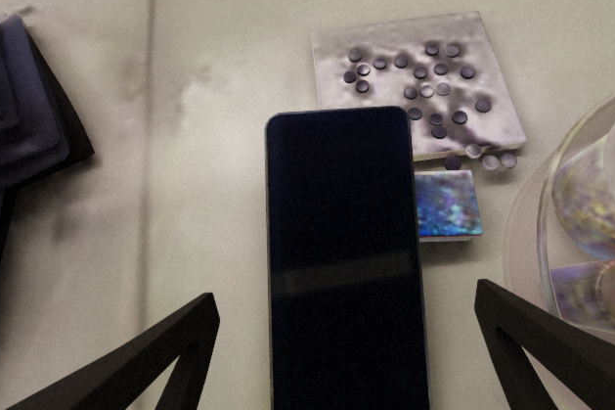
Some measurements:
Work out how the tool tip must move in its own frame to touch the black phone seen at (338, 178). Answer in a sentence.
Answer: Measured from the fingertips in the gripper frame, the black phone seen at (338, 178) lies 2 mm left, 22 mm up and 58 mm forward.
Work out how the tool tip must move in its own frame to touch the surface at (6, 117). Answer in a sentence.
Answer: Measured from the fingertips in the gripper frame, the surface at (6, 117) lies 176 mm left, 49 mm up and 75 mm forward.
Work out how the tool tip must move in its own frame to touch the surface at (392, 358). Answer in a sentence.
Answer: Measured from the fingertips in the gripper frame, the surface at (392, 358) lies 23 mm right, 52 mm down and 17 mm forward.
